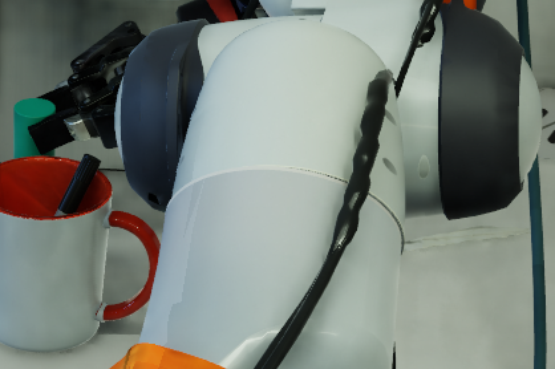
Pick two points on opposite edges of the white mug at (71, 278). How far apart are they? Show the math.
Real span ≈ 13.0 cm
Endpoints: (65, 158), (75, 347)
Span in pixels = √((75 - 65)² + (347 - 158)²) = 189 px
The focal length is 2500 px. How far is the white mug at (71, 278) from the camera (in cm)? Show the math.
Depth = focal length × real span / span in pixels = 2500 × 13.0 / 189 = 172.0 cm
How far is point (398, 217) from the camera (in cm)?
114.2
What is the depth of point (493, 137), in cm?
122.9
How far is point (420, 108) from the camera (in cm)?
123.1
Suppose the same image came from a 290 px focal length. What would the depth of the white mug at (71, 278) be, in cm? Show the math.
Depth = focal length × real span / span in pixels = 290 × 13.0 / 189 = 19.9 cm
